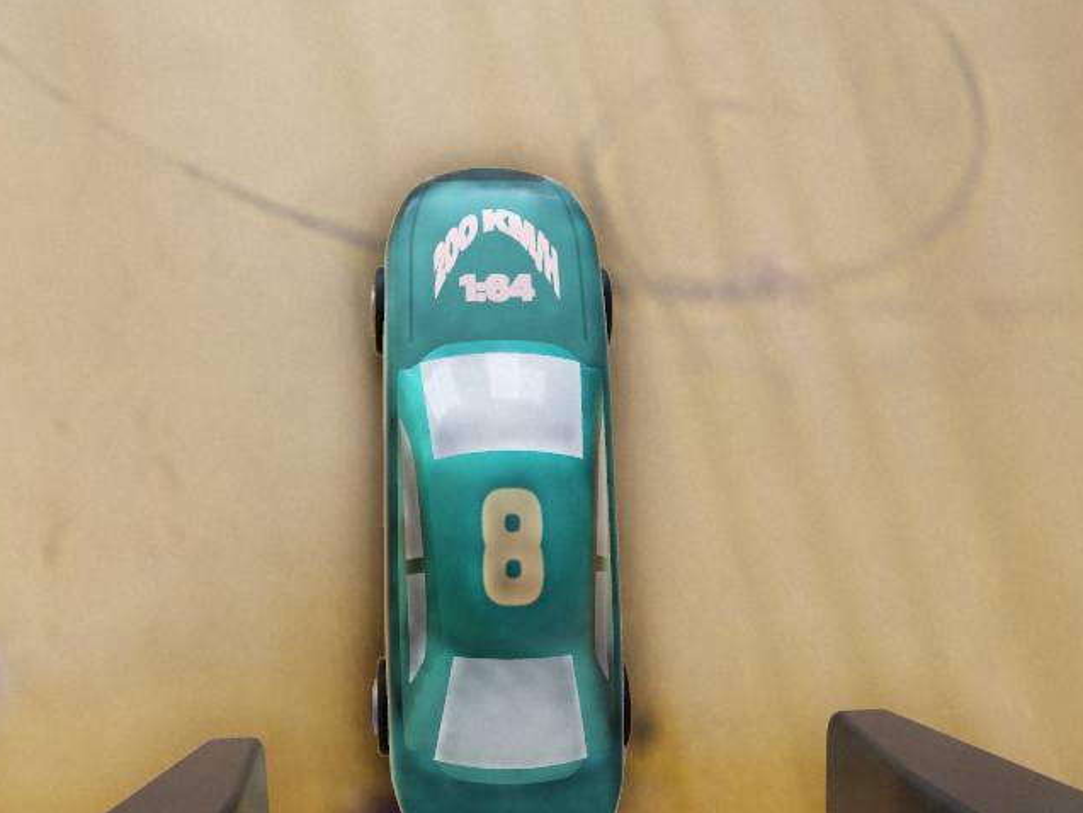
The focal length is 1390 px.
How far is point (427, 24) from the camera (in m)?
0.165
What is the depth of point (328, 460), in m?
0.152
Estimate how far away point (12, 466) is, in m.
0.151
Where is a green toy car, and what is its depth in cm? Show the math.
Pixel: (480, 653)
Opposite edges: (384, 511), (616, 509)
Size in the image = sqrt((616 - 384)^2 + (511 - 509)^2) = 232 px
Real size ≈ 2.3 cm
Depth = focal length * real size / size in the image = 1390 * 2.3 / 232 = 13.8 cm
